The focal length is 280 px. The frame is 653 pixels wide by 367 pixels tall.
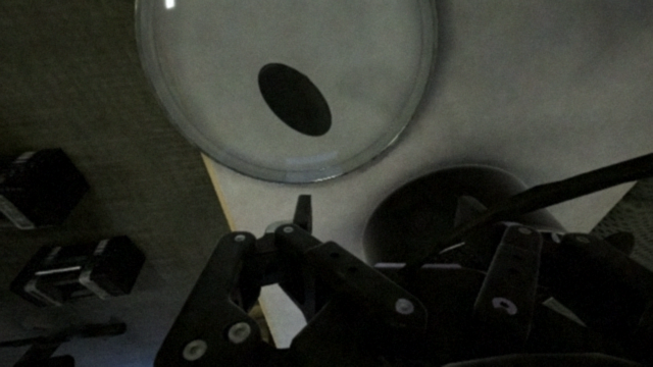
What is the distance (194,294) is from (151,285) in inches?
55.07

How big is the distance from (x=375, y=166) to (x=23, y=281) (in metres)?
1.187

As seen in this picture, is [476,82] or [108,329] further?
[108,329]

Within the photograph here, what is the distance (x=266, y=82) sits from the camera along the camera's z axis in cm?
18.3

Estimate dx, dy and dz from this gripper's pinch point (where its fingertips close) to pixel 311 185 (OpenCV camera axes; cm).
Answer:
(-5.0, -0.9, 16.0)

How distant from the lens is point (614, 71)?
0.274 m

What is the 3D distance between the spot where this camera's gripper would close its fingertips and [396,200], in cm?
15.2

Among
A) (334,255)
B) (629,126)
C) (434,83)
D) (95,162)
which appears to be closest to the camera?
(334,255)

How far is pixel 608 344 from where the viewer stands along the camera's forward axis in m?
0.068

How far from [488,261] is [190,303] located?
0.401ft

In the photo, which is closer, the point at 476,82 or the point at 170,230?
the point at 476,82

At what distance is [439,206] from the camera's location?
28.0 cm

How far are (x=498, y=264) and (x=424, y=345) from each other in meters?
0.038

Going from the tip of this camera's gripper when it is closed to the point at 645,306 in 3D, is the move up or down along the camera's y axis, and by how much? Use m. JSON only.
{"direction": "down", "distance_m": 0.024}

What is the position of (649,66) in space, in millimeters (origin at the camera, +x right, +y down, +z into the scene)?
(315, -114, 274)

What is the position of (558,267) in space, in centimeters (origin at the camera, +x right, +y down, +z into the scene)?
(9.0, 3.3, 10.9)

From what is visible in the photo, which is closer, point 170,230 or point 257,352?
point 257,352

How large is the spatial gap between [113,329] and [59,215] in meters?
0.958

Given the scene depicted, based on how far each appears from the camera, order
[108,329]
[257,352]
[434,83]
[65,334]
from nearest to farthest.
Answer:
[257,352]
[434,83]
[65,334]
[108,329]

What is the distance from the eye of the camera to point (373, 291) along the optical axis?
3.00 inches

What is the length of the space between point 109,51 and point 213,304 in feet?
2.497

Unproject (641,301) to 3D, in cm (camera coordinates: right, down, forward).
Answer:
(9.3, 3.5, 8.3)

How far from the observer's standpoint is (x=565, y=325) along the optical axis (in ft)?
0.240

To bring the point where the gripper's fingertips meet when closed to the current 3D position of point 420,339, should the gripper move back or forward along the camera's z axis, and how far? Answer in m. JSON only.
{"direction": "back", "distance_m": 0.103}

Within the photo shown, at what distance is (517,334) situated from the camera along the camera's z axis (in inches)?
2.55

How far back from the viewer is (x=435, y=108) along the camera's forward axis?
28.1 centimetres

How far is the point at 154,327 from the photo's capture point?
146.4 cm
